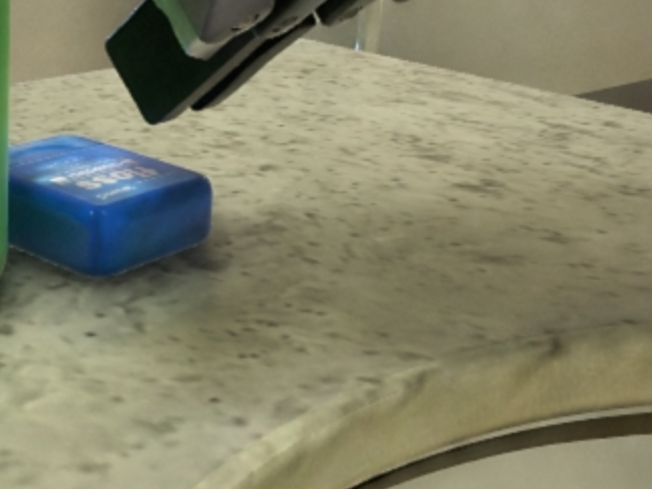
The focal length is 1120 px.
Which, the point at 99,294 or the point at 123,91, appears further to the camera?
the point at 123,91

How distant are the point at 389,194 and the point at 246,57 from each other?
8.1 cm

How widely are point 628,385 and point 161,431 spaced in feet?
0.345

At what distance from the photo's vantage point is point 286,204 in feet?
0.953

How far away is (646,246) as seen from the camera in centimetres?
28.1

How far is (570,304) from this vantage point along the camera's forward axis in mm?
243

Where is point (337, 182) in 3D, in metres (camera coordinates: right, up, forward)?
(0.003, 0.017, 0.311)

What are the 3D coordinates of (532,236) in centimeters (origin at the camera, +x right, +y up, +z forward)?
(5.1, 0.2, 28.1)

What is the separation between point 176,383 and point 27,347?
0.099 ft

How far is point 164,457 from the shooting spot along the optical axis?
17.3 cm

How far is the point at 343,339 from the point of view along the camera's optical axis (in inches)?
8.59

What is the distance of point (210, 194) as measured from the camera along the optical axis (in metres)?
0.252

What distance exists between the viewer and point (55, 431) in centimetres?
17.8

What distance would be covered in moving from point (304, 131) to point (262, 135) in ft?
0.051

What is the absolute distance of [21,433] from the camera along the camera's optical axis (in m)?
0.176
